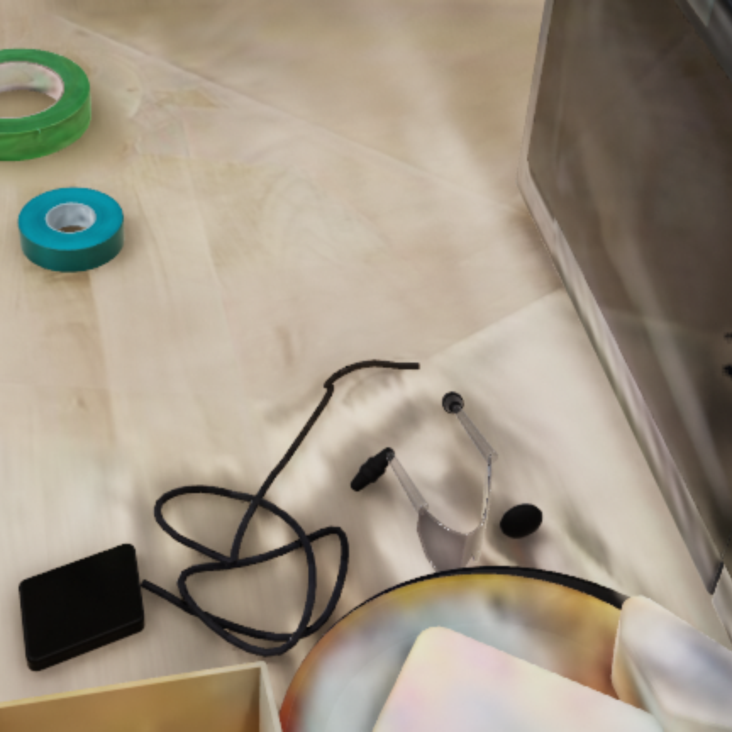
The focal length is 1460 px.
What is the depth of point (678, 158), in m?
0.765
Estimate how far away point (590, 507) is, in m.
0.854
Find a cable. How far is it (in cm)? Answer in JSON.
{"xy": [166, 595], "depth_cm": 78.7}
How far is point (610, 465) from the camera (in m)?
0.880
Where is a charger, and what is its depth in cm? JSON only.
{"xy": [85, 607], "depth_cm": 77.4}
